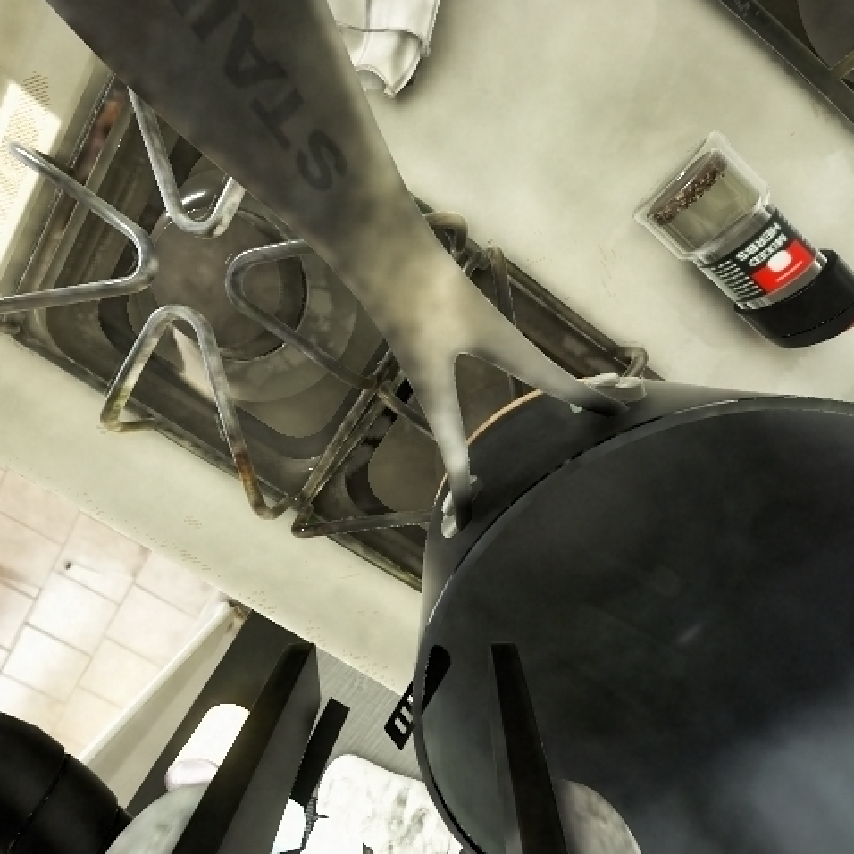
### Gripper needs to go left or right to reach the burner grate located at 401,519?
Confirmed: left.

### What side-to-side motion aligns the claw with pixel 115,218?
150 millimeters to the left.

### In the wrist camera image, what side-to-side and up-down translation aligns the tool tip with the glass spice jar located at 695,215?
134 millimeters to the right and 152 millimeters up.

### Is pixel 585,470 on the left or right of the gripper as seen in the photo?
Going by the photo, right.

### From the gripper's perspective, how far above or below its aim is pixel 115,218?
Offset is 150 millimeters up.

### Follow the gripper's pointing line: does it get within 33 millimeters of pixel 309,483? Reply YES or NO.
NO.

### which way in the cam pic up or down so the jaws face pixel 585,470
Up, toward pixel 585,470.

